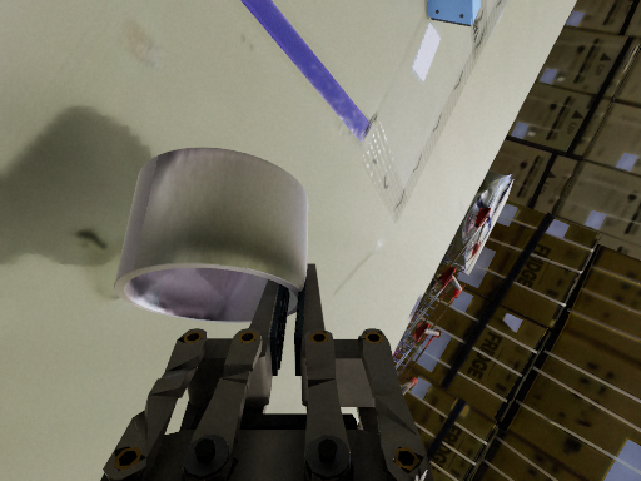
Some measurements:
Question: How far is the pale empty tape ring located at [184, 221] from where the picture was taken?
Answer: 14.7 cm

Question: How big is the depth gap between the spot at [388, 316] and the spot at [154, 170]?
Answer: 81.3 cm

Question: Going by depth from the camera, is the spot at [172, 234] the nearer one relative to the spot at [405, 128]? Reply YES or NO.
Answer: YES

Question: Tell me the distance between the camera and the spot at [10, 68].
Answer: 17.3 cm

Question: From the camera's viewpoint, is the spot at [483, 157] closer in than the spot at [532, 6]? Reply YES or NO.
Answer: NO

